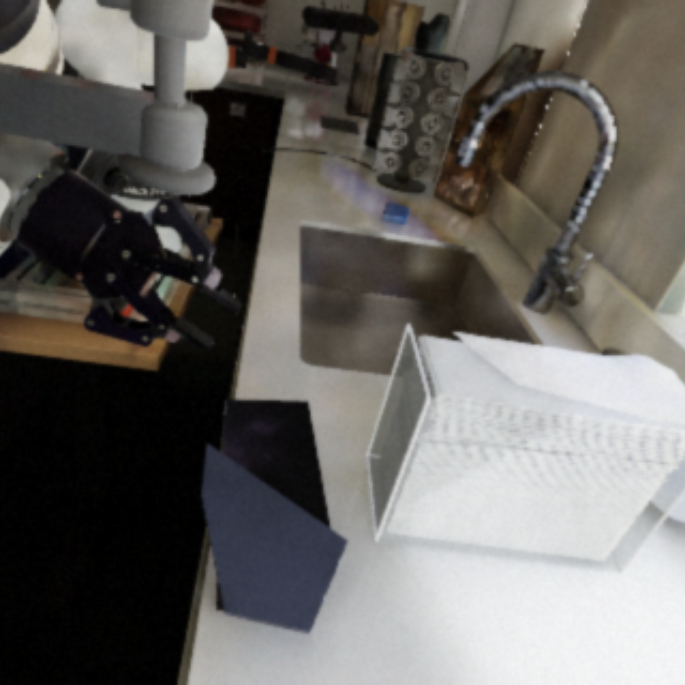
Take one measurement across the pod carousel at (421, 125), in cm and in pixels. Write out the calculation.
Physical size ≈ 18.7 cm
Endpoints: (383, 116), (451, 132)
Apparent size = √((451 - 383)² + (132 - 116)²) = 70 px
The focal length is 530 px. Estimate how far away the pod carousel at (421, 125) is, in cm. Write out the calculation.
Distance from the camera = focal length · physical size / apparent size = 530 · 18.7 / 70 = 141.6 cm
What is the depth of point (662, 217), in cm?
83.3
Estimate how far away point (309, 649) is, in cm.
40.8
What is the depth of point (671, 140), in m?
0.837
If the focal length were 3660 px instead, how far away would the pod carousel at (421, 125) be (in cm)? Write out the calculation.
Distance from the camera = focal length · physical size / apparent size = 3660 · 18.7 / 70 = 977.7 cm
